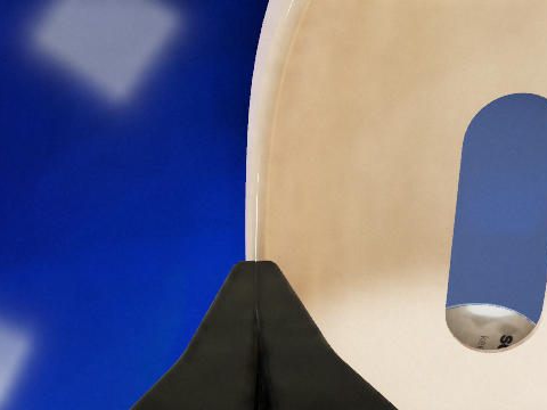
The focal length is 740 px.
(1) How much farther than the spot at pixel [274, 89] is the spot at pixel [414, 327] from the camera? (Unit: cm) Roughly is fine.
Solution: 3
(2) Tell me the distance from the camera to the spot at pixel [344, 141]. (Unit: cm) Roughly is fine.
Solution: 13
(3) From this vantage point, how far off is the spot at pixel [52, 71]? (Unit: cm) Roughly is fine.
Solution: 15
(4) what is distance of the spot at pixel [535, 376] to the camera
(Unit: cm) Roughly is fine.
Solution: 15
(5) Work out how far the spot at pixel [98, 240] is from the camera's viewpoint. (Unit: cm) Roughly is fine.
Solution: 17
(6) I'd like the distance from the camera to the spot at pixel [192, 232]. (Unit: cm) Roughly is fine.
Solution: 17
